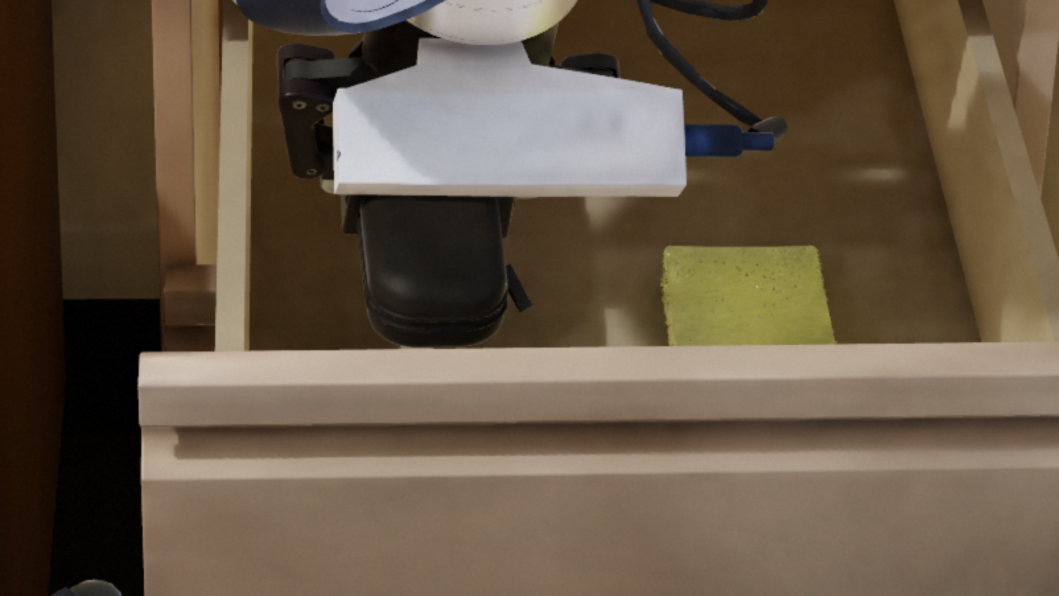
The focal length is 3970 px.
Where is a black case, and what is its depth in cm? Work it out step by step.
Pixel: (448, 242)
Edges: (362, 270), (514, 270)
Apparent span = 514 - 362 = 152 px
True span ≈ 6.5 cm
Distance from the camera = focal length * true span / apparent span = 3970 * 6.5 / 152 = 169.8 cm
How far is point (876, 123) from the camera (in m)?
1.846
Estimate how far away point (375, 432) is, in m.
1.484
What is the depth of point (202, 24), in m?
1.910
